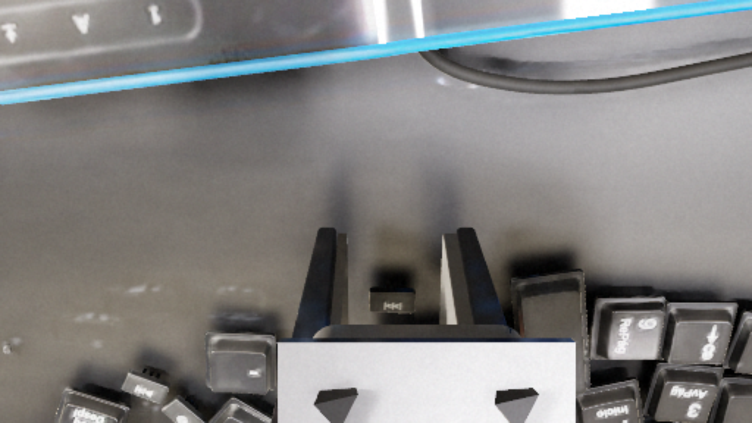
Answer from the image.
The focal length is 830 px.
<question>I want to touch the small keycap at 378,303. How should I move, in my own frame? Report lengths in mm. Count right and up and forward as positive.</question>
<answer>[-4, -10, 8]</answer>
<question>sideways and vertical correction to aim the gripper at point 384,219? Report lengths in mm. Use signs: + is right and up.</question>
<answer>[-3, 9]</answer>
<question>Determine if the end effector, advanced 36 millimetres along its pointing direction, would still be short of point 201,297. True or false?</question>
<answer>false</answer>
